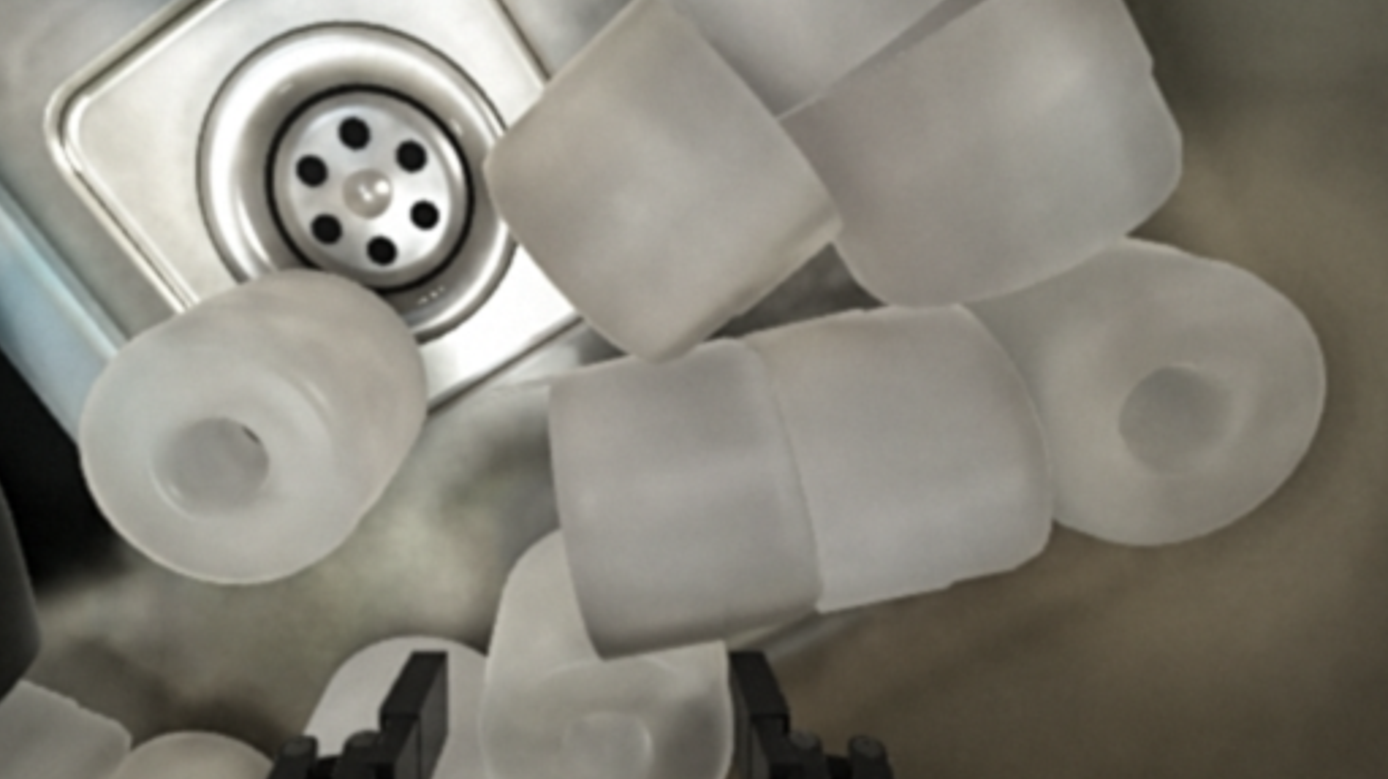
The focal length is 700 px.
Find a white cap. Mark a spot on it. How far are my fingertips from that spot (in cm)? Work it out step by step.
Where the fingertips would meet: at (586, 700), depth ~ 14.1 cm
White cap: at (634, 221), depth ~ 10.1 cm
Forward = object depth - fingertip depth = 10.1 - 14.1 = -4.0 cm
Right of the fingertips ~ 0.8 cm
Down from the fingertips ~ -9.2 cm
Distance = sqrt(forward**2 + right**2 + down**2) = sqrt((-4.0)**2 + 0.8**2 + (-9.2)**2) = 10.1 cm
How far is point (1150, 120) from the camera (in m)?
0.097
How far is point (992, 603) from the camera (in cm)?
15.7
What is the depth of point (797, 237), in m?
0.107
